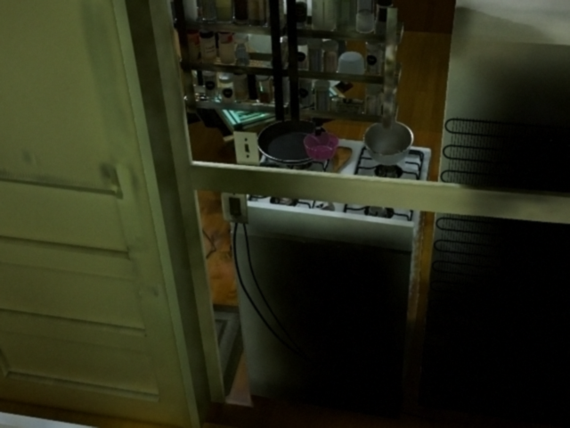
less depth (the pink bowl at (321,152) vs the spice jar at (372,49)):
spice jar
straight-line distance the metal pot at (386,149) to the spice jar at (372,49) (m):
0.8
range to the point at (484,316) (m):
2.8
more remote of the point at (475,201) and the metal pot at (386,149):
metal pot at (386,149)
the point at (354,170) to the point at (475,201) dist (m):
0.6
